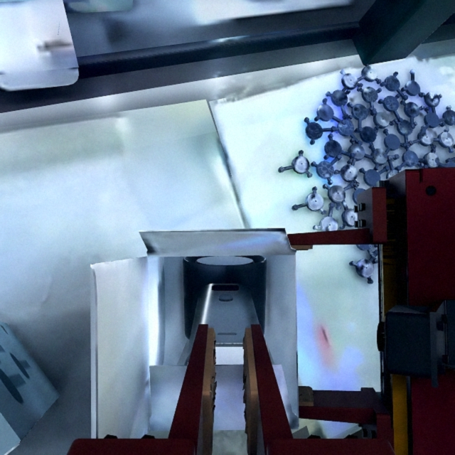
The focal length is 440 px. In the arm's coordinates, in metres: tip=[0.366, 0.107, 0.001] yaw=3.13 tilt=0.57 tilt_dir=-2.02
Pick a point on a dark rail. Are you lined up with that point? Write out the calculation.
Dark rail: pixel (141, 61)
Spot straight below the gripper: (217, 354)
Gap right in the image ≈ -0.028 m
Gap up in the image ≈ 0.260 m
Image right, in the arm's axes = (cos(yaw), sin(yaw)) = (cos(3.13), sin(3.13)) = (-1.000, 0.012)
Image up, in the arm's axes = (-sin(yaw), cos(yaw)) = (-0.012, -1.000)
Move = gap right × image right + gap up × image up = -0.028 × (-1.000, 0.012) + 0.260 × (-0.012, -1.000) = (0.025, -0.260) m
Target = tip + move = (0.366, 0.107) + (0.025, -0.260) = (0.391, -0.153) m
Length of the move = √(0.025² + (-0.260)²) = 0.261 m
Lined up (within 0.02 m)? 0.261 ≥ 0.02, so no
